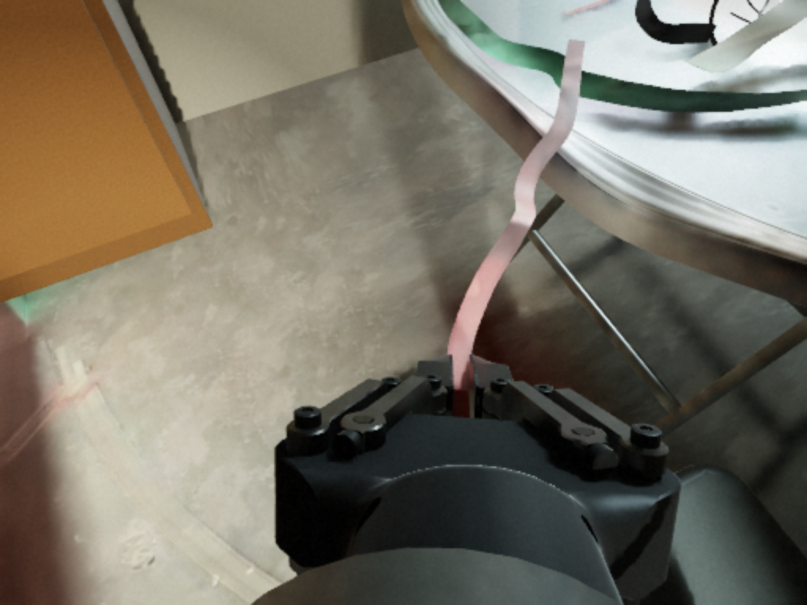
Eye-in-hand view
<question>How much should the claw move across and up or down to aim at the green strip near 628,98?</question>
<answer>Right 12.8 centimeters / up 14.2 centimeters.</answer>
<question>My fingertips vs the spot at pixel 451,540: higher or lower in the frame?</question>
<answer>Higher.</answer>
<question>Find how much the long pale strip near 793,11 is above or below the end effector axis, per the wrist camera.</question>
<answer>Up 21.1 centimeters.</answer>
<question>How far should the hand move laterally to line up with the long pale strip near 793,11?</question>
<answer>Right 26.2 centimeters.</answer>
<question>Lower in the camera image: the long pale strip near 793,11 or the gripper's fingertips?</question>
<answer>The gripper's fingertips.</answer>
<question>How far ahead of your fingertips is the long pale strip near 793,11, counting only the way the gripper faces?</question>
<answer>25.8 centimeters.</answer>
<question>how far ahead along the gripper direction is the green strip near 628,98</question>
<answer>21.7 centimeters.</answer>
